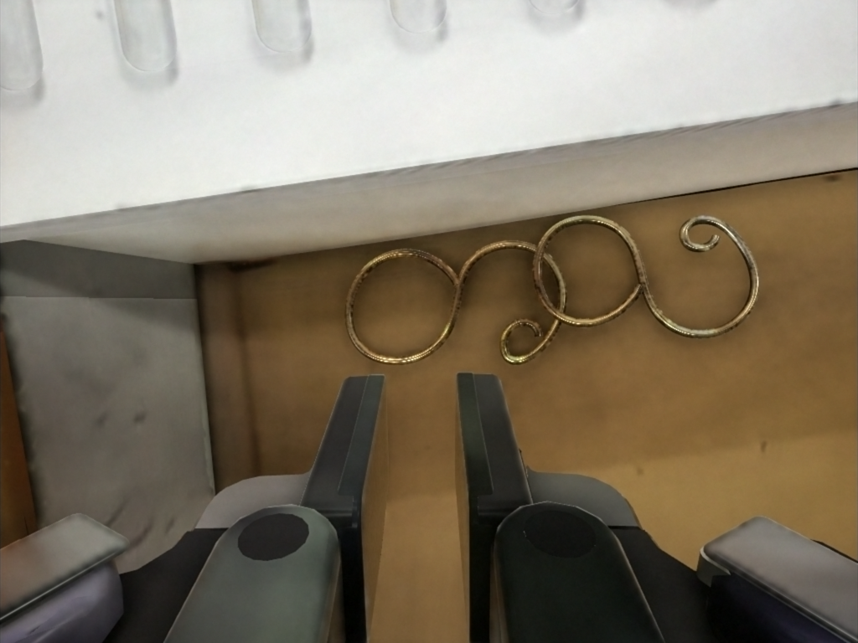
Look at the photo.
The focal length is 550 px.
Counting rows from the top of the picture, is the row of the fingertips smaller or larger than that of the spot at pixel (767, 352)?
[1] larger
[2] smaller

[1]

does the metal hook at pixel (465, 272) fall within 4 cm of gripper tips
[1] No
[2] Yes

[1]

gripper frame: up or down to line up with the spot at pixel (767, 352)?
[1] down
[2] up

[1]

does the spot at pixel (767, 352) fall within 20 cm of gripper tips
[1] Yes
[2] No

[1]

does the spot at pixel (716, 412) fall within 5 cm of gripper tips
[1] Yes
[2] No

[2]

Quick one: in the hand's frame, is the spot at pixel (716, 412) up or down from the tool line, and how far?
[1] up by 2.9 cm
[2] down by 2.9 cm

[2]

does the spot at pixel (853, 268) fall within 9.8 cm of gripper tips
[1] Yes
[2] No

[2]

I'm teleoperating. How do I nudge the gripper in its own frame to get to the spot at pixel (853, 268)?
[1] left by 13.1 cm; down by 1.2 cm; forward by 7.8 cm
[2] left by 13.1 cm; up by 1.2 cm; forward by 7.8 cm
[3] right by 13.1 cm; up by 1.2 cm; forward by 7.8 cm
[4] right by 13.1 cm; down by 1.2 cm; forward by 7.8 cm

[3]

